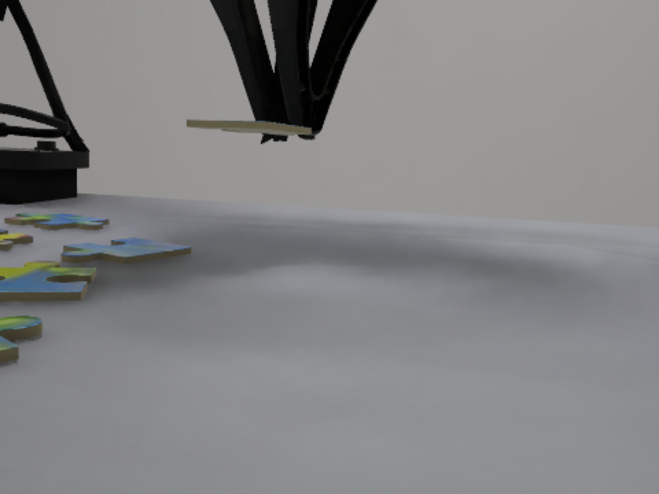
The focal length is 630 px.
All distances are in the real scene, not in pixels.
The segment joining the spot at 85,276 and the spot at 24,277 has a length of 0.6 in.
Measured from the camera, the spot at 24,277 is 6.3 in away.
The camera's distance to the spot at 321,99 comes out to 9.3 in.
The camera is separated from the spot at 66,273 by 6.6 in.
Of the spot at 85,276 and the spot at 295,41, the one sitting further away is the spot at 295,41.
